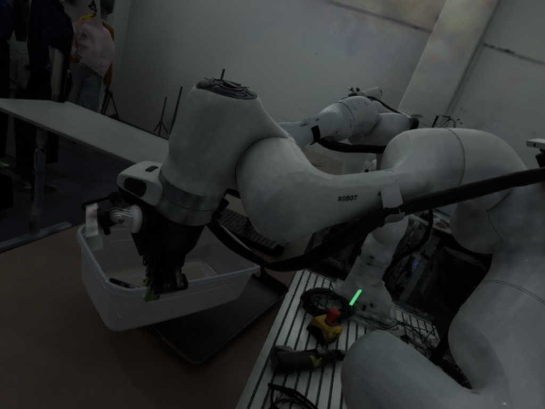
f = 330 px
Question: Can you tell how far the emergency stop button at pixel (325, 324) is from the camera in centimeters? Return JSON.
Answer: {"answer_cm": 102.1}

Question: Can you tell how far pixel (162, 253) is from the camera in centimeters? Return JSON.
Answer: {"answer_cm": 47.6}

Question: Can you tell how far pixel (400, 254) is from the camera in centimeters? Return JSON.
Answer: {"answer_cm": 120.0}

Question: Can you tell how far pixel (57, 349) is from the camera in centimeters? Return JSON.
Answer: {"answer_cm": 56.6}

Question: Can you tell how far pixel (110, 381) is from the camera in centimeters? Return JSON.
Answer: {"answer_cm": 54.6}

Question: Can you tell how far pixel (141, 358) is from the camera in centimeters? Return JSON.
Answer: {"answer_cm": 60.3}

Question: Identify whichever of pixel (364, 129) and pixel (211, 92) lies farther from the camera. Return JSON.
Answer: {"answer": "pixel (364, 129)"}

